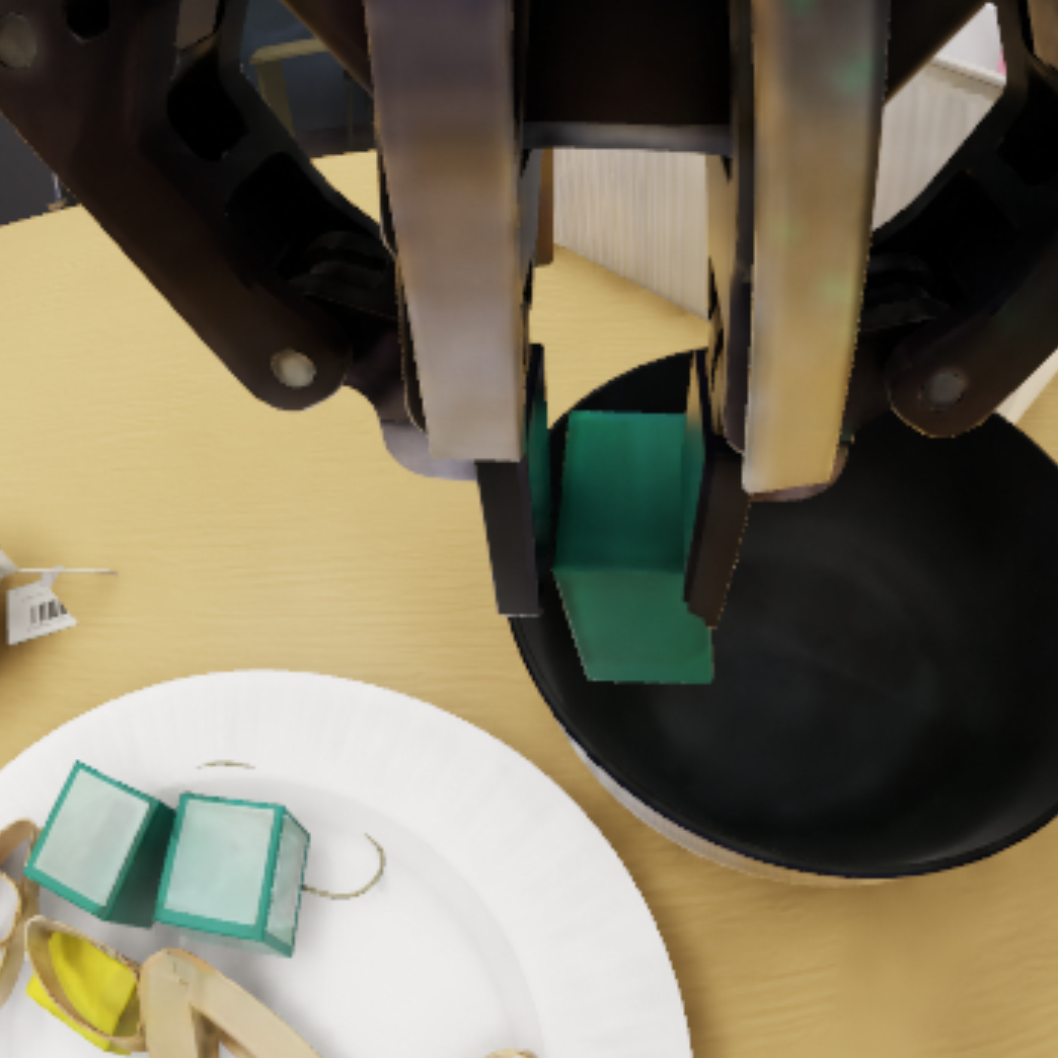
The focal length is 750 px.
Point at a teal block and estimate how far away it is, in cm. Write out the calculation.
Location: (606, 481)
Opposite edges: (632, 414), (632, 681)
Size in the image = 681 − 414 = 267 px
Actual size ≈ 4.5 cm
Depth = focal length × actual size / size in the image = 750 × 4.5 / 267 = 12.6 cm
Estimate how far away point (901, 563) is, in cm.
23.8
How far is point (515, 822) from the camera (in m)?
0.175
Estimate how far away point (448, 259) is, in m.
0.061
